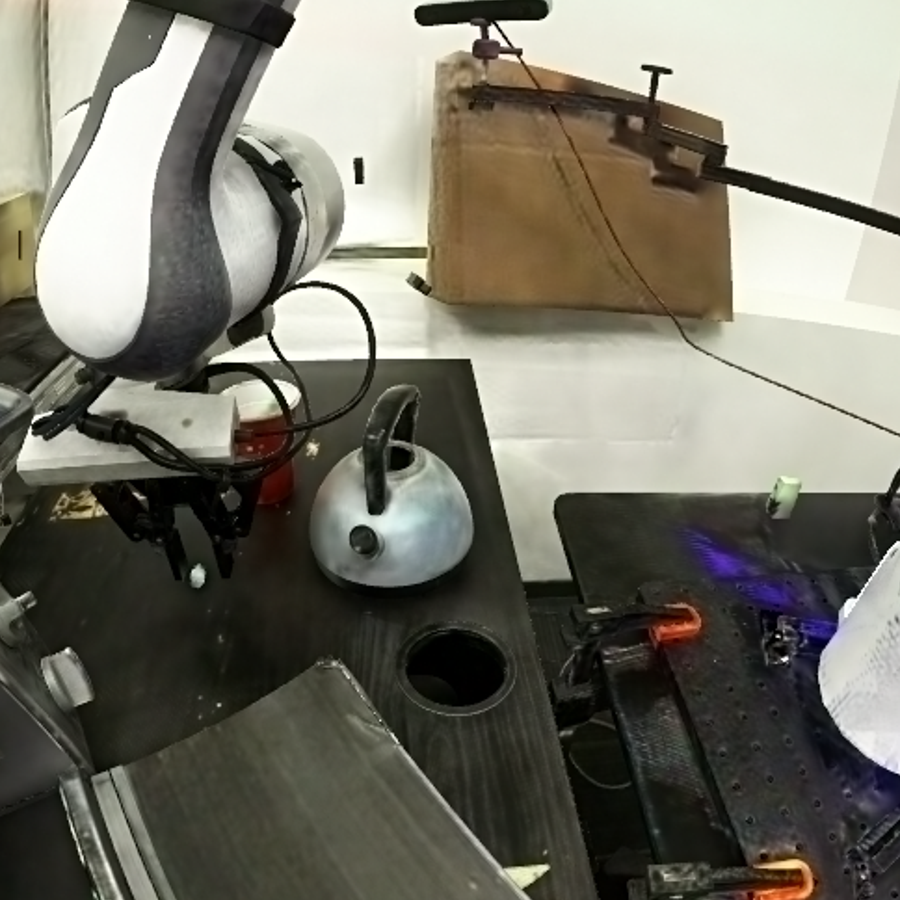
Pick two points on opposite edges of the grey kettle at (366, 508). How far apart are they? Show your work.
Real size ≈ 12.3 cm
Edges: (310, 534), (451, 471)
Size in the image = √((451 − 310)² + (534 − 471)²) = 154 px
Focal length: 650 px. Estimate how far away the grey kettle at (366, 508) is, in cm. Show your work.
Depth = focal length × real size ÷ size in the image = 650 × 12.3 ÷ 154 = 51.9 cm
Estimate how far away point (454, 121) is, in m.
0.908
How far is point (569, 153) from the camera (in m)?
0.961
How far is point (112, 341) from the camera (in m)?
0.212
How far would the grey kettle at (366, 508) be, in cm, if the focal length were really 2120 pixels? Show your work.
Depth = focal length × real size ÷ size in the image = 2120 × 12.3 ÷ 154 = 169.3 cm
